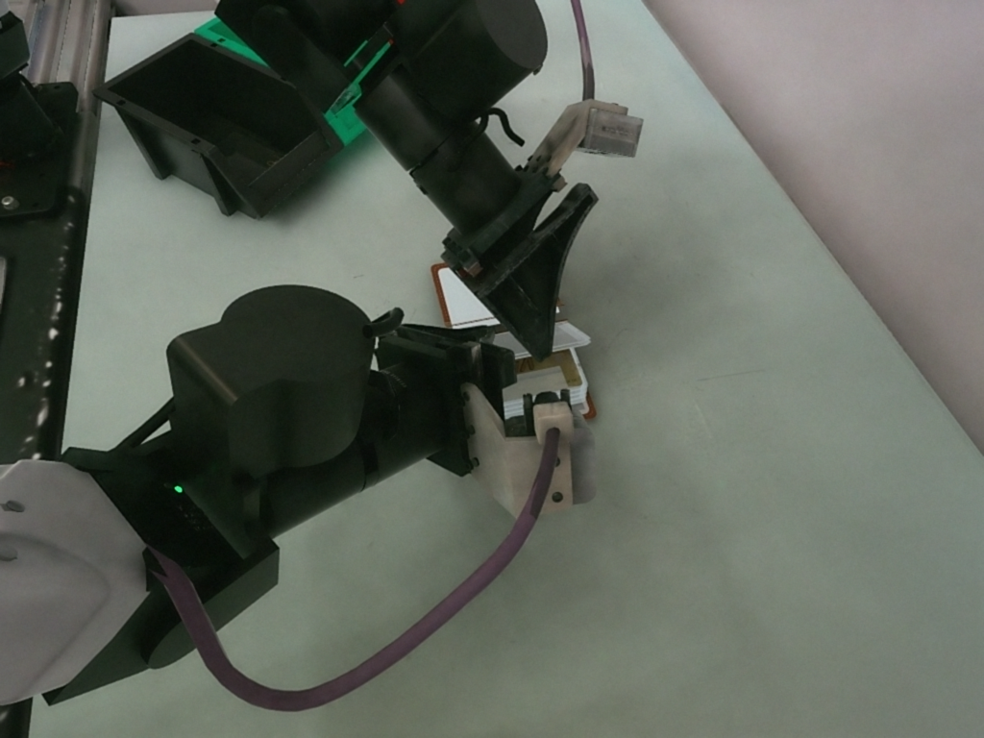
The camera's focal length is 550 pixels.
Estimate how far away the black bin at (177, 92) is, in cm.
54.4
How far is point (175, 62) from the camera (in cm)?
53.5
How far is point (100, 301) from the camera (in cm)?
47.6
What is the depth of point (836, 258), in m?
0.583
